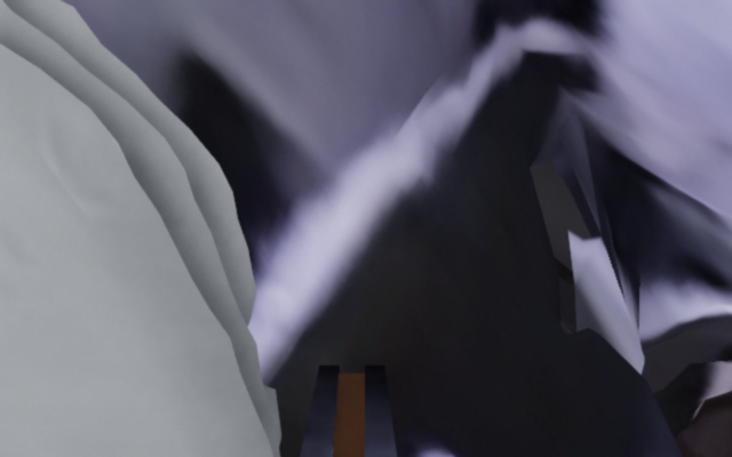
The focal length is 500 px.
In the real scene, the spot at pixel <673, 31> and the spot at pixel <8, 431> are separated by 126mm, point to point.
Comparing how far the spot at pixel <673, 31> and the spot at pixel <669, 214> are from the camera, the nearer is the spot at pixel <673, 31>.
Seen from the camera, the spot at pixel <486, 165> lies at a depth of 106mm.
